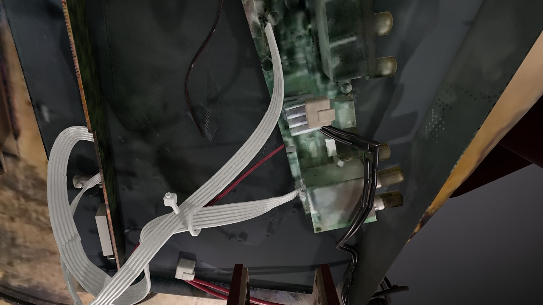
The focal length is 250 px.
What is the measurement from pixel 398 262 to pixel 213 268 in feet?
4.62

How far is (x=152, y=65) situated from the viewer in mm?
126

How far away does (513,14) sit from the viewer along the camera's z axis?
0.10 metres

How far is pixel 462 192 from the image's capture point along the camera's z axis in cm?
79.1

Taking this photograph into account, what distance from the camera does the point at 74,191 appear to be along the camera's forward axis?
16.4cm

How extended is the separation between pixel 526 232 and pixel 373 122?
5.367 feet

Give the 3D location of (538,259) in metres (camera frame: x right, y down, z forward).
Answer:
(1.387, 0.554, 1.292)

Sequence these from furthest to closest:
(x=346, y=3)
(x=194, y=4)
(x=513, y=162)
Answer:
1. (x=513, y=162)
2. (x=194, y=4)
3. (x=346, y=3)

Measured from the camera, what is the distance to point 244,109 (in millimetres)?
137

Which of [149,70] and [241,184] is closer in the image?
[149,70]

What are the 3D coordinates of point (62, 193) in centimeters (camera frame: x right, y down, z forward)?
(-9.4, 1.9, 11.2)

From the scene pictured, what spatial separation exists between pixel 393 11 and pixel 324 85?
4.4 centimetres

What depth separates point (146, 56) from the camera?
0.407 feet

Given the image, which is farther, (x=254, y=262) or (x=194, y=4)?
(x=254, y=262)

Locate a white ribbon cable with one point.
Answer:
(105,295)

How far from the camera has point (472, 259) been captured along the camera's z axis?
1.30m

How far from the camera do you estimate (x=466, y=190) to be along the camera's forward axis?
788 mm

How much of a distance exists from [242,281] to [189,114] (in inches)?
3.52

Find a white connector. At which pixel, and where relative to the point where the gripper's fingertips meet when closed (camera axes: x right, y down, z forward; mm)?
[184,273], offset (-71, 34, 78)
